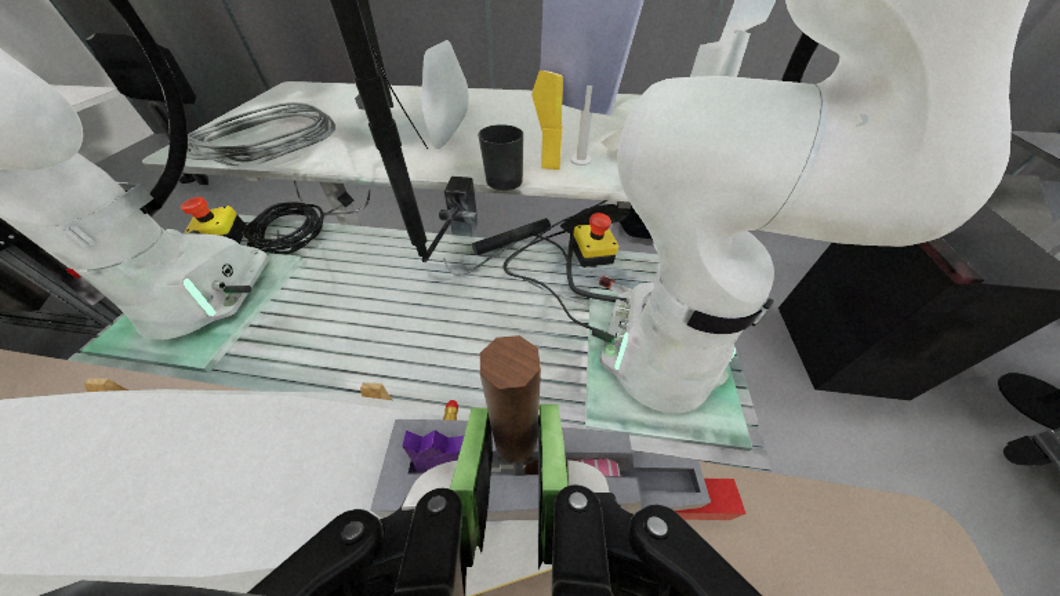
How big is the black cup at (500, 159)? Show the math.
True span ~ 13.5 cm
Edges: (500, 124), (500, 190)
Span in pixels = 190 - 124 = 66 px
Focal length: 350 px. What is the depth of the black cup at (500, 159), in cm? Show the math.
Depth = focal length * true span / span in pixels = 350 * 13.5 / 66 = 71.6 cm
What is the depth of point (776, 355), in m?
1.45
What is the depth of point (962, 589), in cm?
27.0
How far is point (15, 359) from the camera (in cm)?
40.9
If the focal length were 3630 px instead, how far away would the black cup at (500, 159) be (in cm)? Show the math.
Depth = focal length * true span / span in pixels = 3630 * 13.5 / 66 = 742.5 cm
